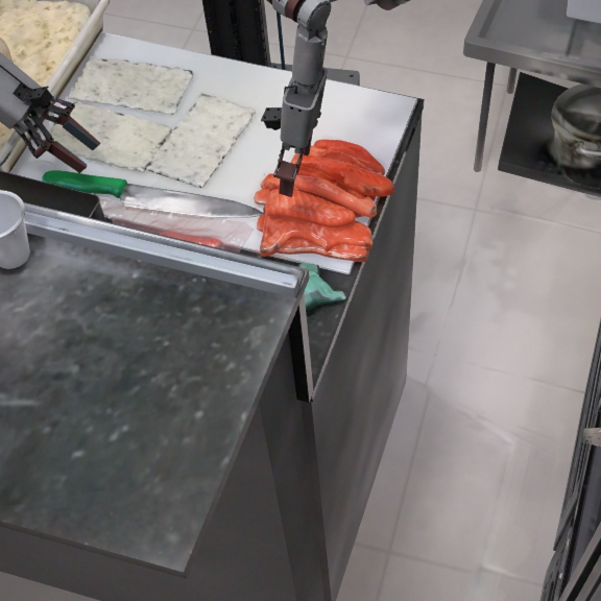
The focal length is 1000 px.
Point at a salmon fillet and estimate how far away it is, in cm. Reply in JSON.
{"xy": [310, 213], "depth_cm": 154.4}
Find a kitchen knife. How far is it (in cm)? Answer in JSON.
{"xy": [112, 184], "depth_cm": 160.7}
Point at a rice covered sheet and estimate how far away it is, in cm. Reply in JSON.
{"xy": [213, 123], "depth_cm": 170.1}
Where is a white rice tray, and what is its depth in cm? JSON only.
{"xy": [59, 80], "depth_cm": 172.3}
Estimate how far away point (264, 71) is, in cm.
178.7
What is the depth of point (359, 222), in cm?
158.0
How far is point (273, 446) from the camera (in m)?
1.347
